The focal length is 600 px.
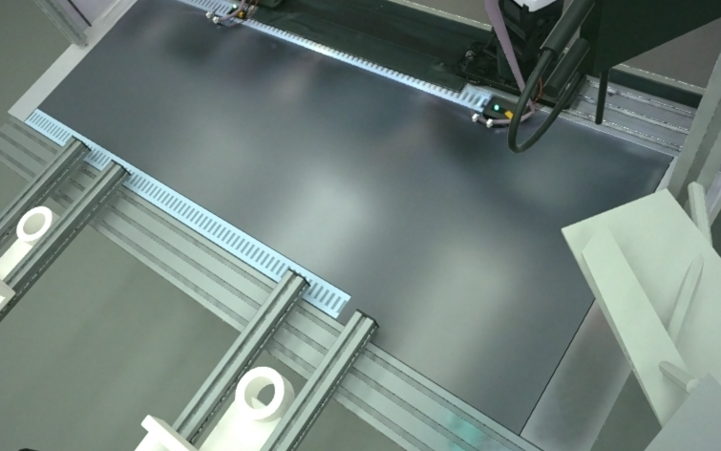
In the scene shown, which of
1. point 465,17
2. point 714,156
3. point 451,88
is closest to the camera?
point 714,156

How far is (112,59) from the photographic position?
4.113ft

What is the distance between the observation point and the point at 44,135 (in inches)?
47.28

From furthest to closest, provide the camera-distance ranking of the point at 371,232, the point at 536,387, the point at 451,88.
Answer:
the point at 451,88 → the point at 371,232 → the point at 536,387

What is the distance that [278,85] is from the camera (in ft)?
3.583

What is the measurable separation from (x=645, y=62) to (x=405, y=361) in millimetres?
586

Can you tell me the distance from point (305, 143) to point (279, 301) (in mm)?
305

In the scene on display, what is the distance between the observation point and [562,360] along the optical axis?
74.3cm

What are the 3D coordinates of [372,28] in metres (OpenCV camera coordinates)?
(0.023, -0.362, 1.097)

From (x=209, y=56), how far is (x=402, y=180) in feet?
1.683

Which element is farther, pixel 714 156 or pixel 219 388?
pixel 219 388

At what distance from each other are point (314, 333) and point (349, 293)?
7.6cm

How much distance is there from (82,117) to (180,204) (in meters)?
0.351

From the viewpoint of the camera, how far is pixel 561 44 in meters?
0.280

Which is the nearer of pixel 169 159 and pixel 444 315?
pixel 444 315

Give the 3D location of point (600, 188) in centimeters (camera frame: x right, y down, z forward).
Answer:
(33.5, -5.1, 83.6)

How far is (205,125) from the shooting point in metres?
1.093

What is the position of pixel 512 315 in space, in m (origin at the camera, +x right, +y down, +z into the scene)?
(0.199, 0.119, 0.785)

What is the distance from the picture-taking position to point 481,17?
104.4 centimetres

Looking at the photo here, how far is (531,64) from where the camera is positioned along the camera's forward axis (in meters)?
0.901

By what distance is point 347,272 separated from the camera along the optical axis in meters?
0.878

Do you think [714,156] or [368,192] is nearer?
[714,156]

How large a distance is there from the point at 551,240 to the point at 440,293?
0.552 ft
